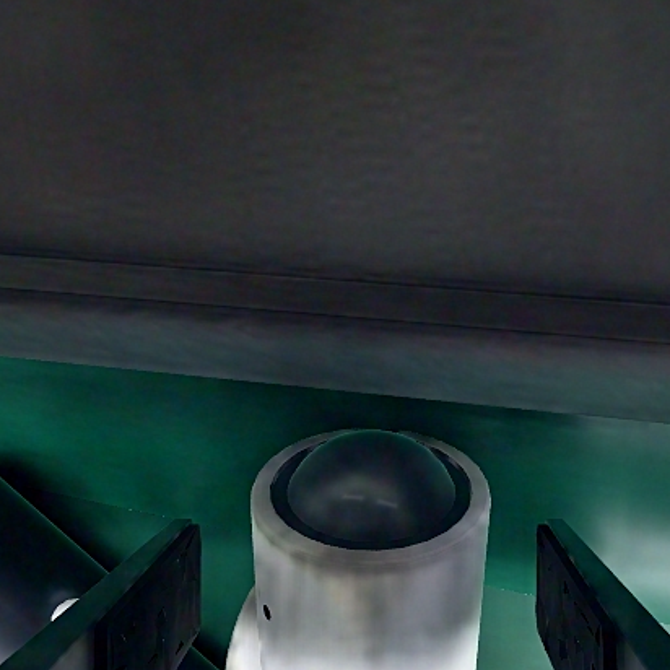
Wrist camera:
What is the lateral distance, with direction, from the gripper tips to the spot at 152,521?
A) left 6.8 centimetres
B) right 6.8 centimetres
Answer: A) left 6.8 centimetres
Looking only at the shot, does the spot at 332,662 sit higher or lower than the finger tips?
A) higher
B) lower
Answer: B) lower
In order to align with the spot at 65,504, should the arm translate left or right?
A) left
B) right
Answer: A) left
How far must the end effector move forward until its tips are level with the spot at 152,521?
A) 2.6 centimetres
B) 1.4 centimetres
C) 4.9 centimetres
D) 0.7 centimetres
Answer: C) 4.9 centimetres
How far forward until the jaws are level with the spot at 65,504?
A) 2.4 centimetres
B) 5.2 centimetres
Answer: B) 5.2 centimetres
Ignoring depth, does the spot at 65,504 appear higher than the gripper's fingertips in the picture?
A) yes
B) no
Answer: A) yes
